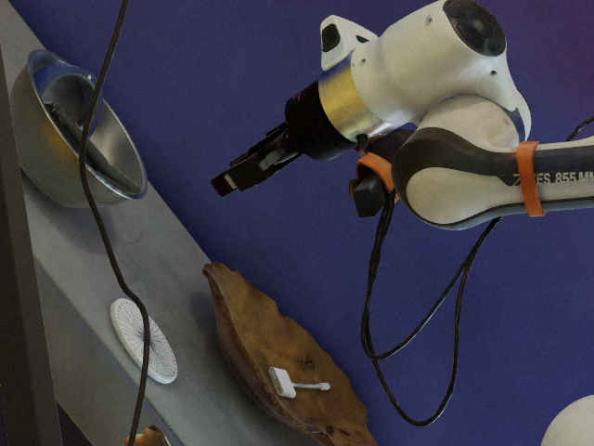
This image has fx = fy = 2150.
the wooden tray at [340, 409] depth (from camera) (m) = 2.6
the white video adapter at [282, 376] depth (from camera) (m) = 2.5
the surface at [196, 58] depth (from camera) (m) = 2.6
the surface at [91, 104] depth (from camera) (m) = 1.7
